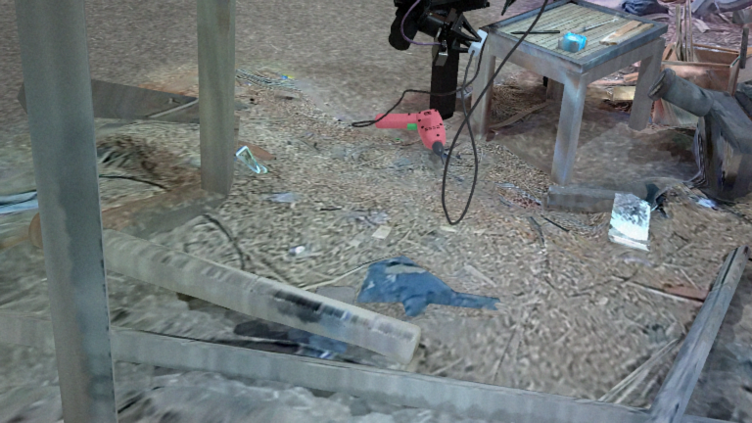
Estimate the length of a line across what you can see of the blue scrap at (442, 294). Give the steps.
Real size ≈ 30.3 cm
Edge pixels: (365, 274), (498, 309)
Size in the image = √((498 - 365)² + (309 - 274)²) = 138 px
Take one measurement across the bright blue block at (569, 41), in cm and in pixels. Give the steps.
Real size ≈ 7.3 cm
Edge pixels: (558, 39), (585, 46)
Size in the image = √((585 - 558)² + (46 - 39)²) = 28 px
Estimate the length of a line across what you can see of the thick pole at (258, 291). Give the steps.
Real size ≈ 8.0 cm
Edge pixels: (251, 315), (263, 277)
Size in the image = √((263 - 251)² + (315 - 277)²) = 40 px
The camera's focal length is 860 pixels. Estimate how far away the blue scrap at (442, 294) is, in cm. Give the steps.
Depth = focal length × real size / size in the image = 860 × 30.3 / 138 = 188.8 cm
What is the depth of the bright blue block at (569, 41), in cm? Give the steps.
Depth = focal length × real size / size in the image = 860 × 7.3 / 28 = 224.2 cm
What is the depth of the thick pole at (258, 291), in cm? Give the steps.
Depth = focal length × real size / size in the image = 860 × 8.0 / 40 = 172.0 cm
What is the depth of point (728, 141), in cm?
213.1
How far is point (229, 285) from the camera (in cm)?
174.2
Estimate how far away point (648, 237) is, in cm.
203.2
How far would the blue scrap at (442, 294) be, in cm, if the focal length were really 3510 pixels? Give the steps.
Depth = focal length × real size / size in the image = 3510 × 30.3 / 138 = 770.7 cm
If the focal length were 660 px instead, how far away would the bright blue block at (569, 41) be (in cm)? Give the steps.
Depth = focal length × real size / size in the image = 660 × 7.3 / 28 = 172.1 cm
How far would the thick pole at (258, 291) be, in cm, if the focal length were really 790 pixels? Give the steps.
Depth = focal length × real size / size in the image = 790 × 8.0 / 40 = 158.0 cm
